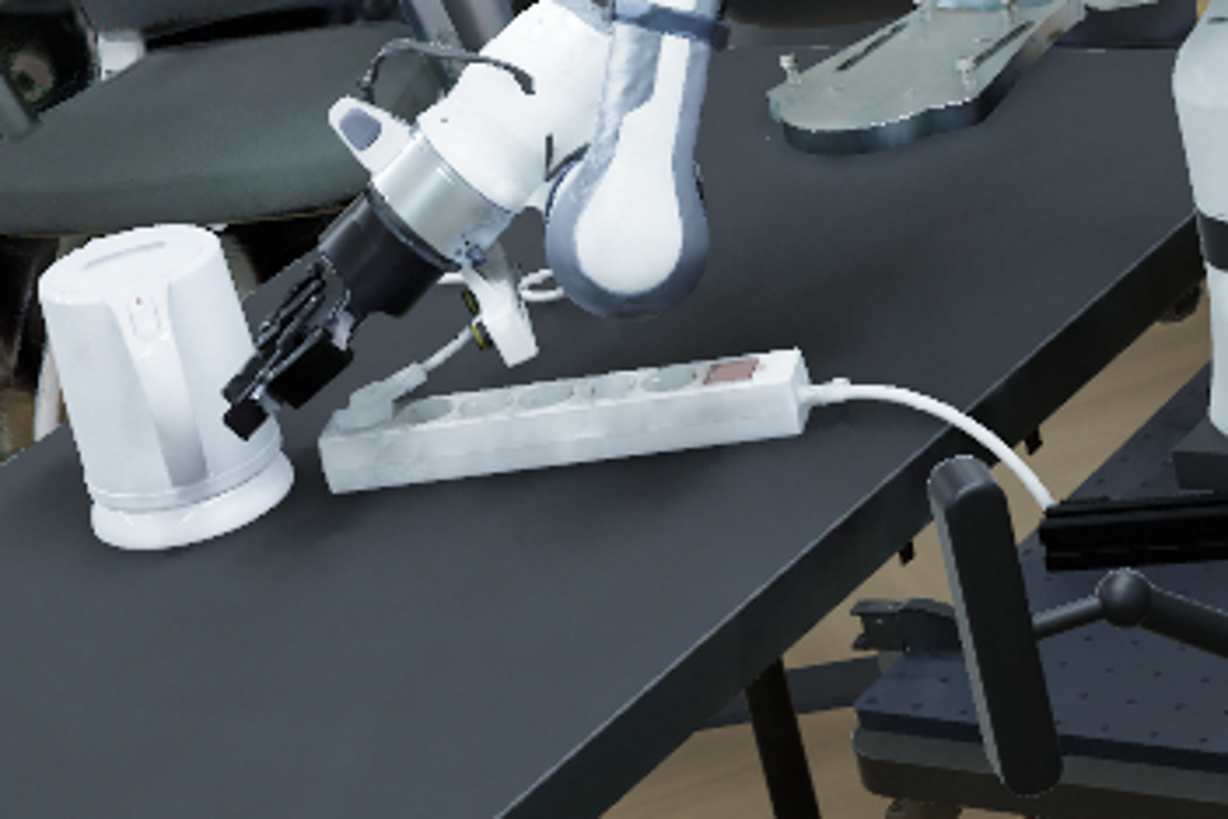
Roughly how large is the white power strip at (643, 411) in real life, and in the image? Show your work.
Real span ≈ 35.4 cm
Edges: (322, 454), (849, 384)
Span in pixels = sqrt((849 - 322)^2 + (454 - 384)^2) = 532 px
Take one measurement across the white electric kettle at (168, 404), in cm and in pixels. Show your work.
Real span ≈ 18.6 cm
Edges: (123, 235), (195, 503)
Span in pixels = sqrt((195 - 123)^2 + (503 - 235)^2) = 278 px
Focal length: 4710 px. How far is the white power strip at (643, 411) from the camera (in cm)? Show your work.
Depth = focal length * real span / span in pixels = 4710 * 35.4 / 532 = 313.4 cm
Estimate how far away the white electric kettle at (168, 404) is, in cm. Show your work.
Depth = focal length * real span / span in pixels = 4710 * 18.6 / 278 = 315.1 cm
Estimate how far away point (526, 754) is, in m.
2.70
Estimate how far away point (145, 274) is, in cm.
307.0
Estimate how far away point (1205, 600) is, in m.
2.67
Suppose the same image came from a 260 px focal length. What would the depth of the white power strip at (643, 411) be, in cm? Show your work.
Depth = focal length * real span / span in pixels = 260 * 35.4 / 532 = 17.3 cm
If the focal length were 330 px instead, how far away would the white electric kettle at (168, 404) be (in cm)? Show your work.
Depth = focal length * real span / span in pixels = 330 * 18.6 / 278 = 22.1 cm
